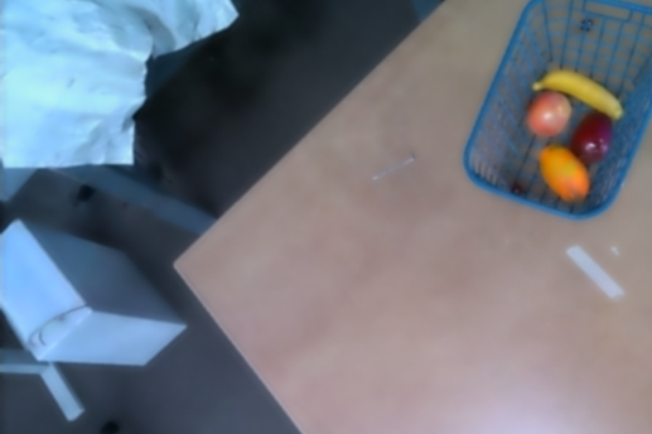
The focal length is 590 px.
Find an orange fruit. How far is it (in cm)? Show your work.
Position in the image: (558, 163)
Opposite edges: (542, 150), (586, 194)
Size in pixels = sqrt((586 - 542)^2 + (194 - 150)^2) = 62 px
Actual size ≈ 11.0 cm
Distance from the camera = focal length * actual size / size in pixels = 590 * 11.0 / 62 = 104.7 cm
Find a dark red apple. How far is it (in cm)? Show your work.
Position in the image: (583, 143)
Opposite edges: (575, 128), (610, 145)
Size in pixels = sqrt((610 - 575)^2 + (145 - 128)^2) = 39 px
Actual size ≈ 6.6 cm
Distance from the camera = focal length * actual size / size in pixels = 590 * 6.6 / 39 = 99.8 cm
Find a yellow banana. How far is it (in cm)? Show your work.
Position in the image: (597, 92)
Opposite edges: (543, 76), (619, 104)
Size in pixels = sqrt((619 - 543)^2 + (104 - 76)^2) = 81 px
Actual size ≈ 13.9 cm
Distance from the camera = focal length * actual size / size in pixels = 590 * 13.9 / 81 = 101.2 cm
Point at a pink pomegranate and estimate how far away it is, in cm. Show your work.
Position in the image: (546, 115)
Opposite edges: (547, 90), (547, 135)
Size in pixels = 135 - 90 = 45 px
Actual size ≈ 7.5 cm
Distance from the camera = focal length * actual size / size in pixels = 590 * 7.5 / 45 = 98.3 cm
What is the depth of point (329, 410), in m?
1.110
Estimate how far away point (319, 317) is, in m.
1.141
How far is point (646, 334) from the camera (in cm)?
99.8
